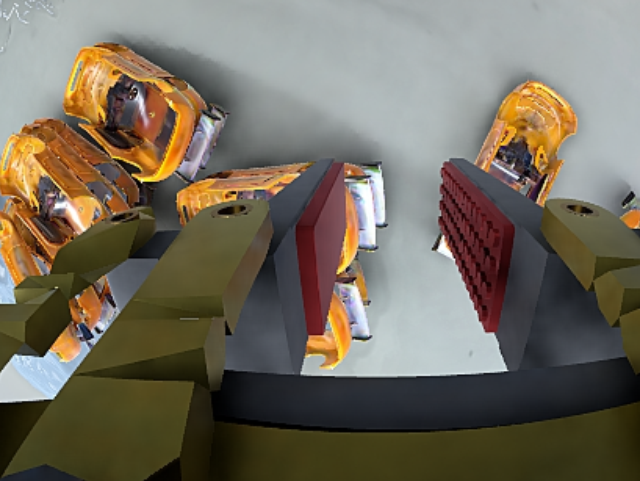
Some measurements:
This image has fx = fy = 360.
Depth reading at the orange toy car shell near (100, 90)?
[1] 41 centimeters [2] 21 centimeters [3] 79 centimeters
[2]
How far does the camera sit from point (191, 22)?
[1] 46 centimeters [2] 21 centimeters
[2]
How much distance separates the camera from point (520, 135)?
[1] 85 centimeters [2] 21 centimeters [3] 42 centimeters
[2]
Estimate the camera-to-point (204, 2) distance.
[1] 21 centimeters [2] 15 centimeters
[1]
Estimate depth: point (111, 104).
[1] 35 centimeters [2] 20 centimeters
[2]
